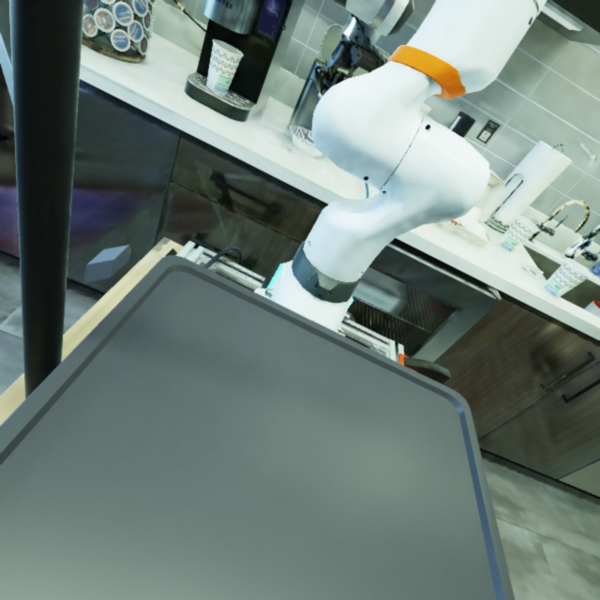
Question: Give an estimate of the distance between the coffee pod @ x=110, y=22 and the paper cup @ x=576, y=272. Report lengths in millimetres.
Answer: About 1501mm

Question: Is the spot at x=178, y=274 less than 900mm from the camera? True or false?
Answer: True

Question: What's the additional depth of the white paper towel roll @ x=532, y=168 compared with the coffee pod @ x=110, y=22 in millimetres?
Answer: About 397mm

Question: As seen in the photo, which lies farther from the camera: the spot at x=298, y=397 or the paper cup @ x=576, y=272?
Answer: The paper cup @ x=576, y=272

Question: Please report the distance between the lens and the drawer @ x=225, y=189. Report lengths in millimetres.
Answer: About 1114mm

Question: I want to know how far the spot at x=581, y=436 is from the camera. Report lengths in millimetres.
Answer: About 1587mm

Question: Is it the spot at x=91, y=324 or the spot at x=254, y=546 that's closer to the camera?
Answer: The spot at x=254, y=546

